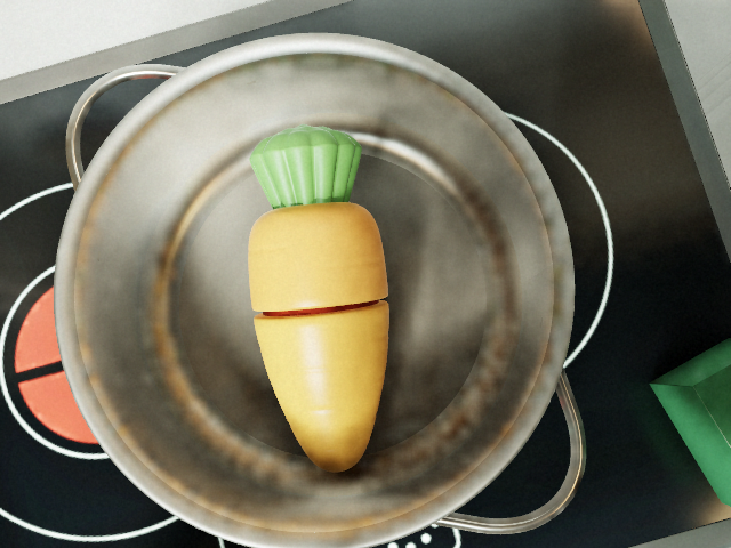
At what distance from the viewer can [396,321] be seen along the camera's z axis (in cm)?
23.7

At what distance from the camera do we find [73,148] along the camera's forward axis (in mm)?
205

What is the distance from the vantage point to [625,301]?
0.234 m

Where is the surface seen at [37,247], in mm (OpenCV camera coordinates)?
(-101, -8, 247)

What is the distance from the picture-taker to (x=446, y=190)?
0.240 m

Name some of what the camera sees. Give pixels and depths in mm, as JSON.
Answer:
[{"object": "carrot", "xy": [334, 376], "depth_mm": 202}]

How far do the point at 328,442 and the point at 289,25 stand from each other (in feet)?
0.424

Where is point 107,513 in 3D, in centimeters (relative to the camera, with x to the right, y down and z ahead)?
(-7.6, 7.0, 23.6)

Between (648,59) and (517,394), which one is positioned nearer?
(517,394)

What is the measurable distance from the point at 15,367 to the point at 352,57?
0.139 meters

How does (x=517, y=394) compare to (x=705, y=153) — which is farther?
(x=705, y=153)

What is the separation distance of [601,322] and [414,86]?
9.0 cm

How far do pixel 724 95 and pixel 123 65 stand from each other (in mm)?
186

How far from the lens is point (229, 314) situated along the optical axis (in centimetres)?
24.0

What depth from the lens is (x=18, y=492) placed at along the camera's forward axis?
238 mm

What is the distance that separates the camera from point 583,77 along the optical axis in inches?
9.57

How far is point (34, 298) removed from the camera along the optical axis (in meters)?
0.245

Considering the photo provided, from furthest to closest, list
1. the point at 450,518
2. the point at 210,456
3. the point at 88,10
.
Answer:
the point at 88,10 > the point at 210,456 > the point at 450,518
